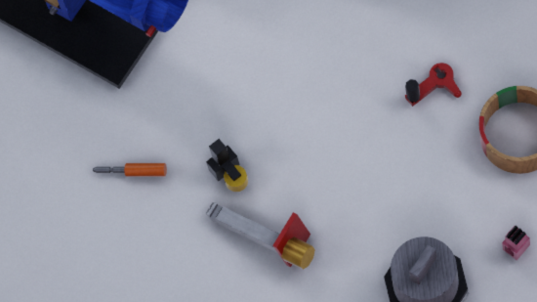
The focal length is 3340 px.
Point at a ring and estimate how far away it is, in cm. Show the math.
Location: (535, 94)
Opposite edges: (519, 86), (519, 173)
Apparent size = 173 - 86 = 87 px
Physical size: about 8.2 cm
Distance from the camera = focal length * physical size / apparent size = 3340 * 8.2 / 87 = 314.8 cm
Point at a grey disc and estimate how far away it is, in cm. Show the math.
Location: (438, 278)
Opposite edges: (387, 291), (463, 272)
Apparent size = sqrt((463 - 387)^2 + (291 - 272)^2) = 78 px
Physical size: about 7.2 cm
Distance from the camera = focal length * physical size / apparent size = 3340 * 7.2 / 78 = 308.3 cm
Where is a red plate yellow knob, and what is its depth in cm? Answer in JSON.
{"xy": [288, 242], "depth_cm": 306.9}
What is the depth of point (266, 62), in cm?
318.0
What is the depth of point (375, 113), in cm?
315.0
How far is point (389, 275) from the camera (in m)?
3.06
